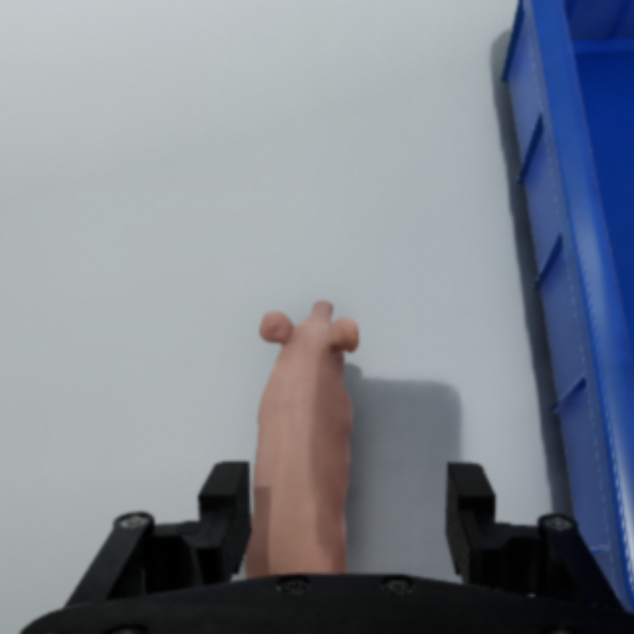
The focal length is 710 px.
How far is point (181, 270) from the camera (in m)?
0.276
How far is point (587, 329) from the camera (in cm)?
19.0
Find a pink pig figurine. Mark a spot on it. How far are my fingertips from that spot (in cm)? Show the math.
Where the fingertips would meet: pixel (347, 506), depth ≈ 16.3 cm
Pink pig figurine: pixel (316, 484), depth ≈ 20.0 cm
Forward = object depth - fingertip depth = 20.0 - 16.3 = 3.7 cm
Right of the fingertips ≈ -0.9 cm
Down from the fingertips ≈ 0.4 cm
Straight-line distance = sqrt(forward^2 + right^2 + down^2) = sqrt(3.7^2 + (-0.9)^2 + 0.4^2) = 3.8 cm
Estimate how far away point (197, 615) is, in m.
0.102
